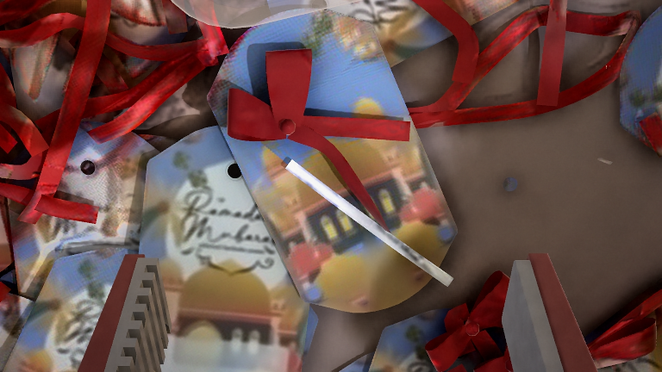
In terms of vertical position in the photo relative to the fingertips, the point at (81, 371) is further down.
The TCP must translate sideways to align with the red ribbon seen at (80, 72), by 7.8 cm to the left.
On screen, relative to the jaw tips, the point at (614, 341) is lower.
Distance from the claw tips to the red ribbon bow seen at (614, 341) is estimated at 14.3 cm.
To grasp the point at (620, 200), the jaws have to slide right.
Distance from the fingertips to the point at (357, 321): 11.4 cm.
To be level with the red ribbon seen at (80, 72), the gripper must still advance 9.3 cm.
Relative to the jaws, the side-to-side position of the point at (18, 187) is 10.2 cm to the left.
